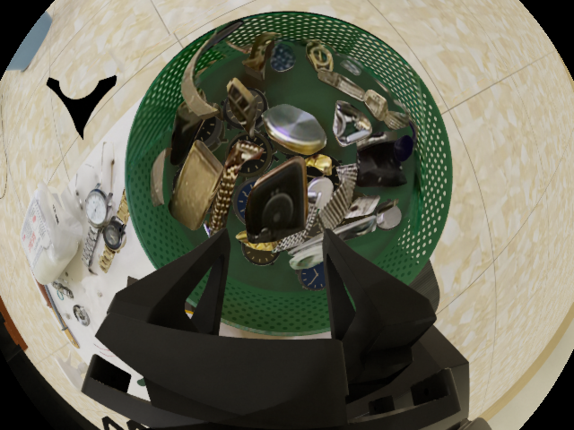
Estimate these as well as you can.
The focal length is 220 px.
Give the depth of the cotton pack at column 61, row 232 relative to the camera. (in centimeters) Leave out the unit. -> 15.1
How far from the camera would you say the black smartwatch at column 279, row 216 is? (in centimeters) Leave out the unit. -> 14.6
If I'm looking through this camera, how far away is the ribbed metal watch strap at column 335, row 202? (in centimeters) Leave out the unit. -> 16.3
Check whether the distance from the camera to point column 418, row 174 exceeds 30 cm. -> no
